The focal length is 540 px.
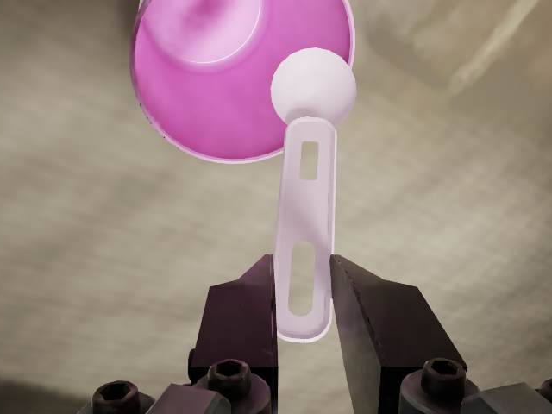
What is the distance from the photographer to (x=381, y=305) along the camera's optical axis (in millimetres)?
91

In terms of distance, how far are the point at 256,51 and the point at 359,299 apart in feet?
0.59

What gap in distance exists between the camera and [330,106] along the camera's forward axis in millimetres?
166

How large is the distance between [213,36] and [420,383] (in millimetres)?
209

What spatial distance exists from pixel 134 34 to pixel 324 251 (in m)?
0.09

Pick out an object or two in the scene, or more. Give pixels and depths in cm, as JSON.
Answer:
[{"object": "spoon", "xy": [300, 102], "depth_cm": 16.7}]

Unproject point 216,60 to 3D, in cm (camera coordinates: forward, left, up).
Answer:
(25.3, 2.8, 6.8)

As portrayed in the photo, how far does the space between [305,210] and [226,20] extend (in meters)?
0.14

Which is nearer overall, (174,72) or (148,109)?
(148,109)

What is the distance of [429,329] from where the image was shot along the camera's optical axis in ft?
0.27

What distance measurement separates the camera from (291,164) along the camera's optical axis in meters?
0.15

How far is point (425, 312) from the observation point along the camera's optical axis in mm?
89

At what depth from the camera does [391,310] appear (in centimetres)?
9.0

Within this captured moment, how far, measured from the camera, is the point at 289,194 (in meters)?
0.15

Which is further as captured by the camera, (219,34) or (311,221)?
(219,34)

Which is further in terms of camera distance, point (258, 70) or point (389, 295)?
point (258, 70)

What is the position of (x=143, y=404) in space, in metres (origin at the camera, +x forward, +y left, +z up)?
(0.064, 0.016, -0.023)

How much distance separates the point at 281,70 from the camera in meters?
0.16
